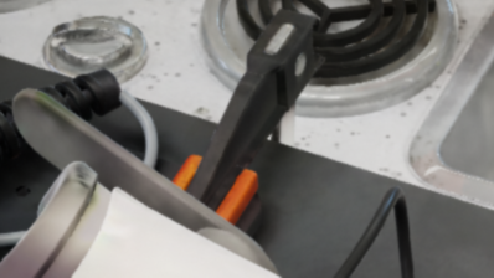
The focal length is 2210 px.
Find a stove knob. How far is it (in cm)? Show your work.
Pixel: (96, 51)
Edges: (50, 42), (134, 42)
Size in pixels = 134 - 50 = 84 px
True size ≈ 4.2 cm
Depth = focal length · true size / size in pixels = 2210 · 4.2 / 84 = 110.5 cm
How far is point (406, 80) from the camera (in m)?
1.111
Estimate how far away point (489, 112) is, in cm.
114.4
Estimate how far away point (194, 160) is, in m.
0.845
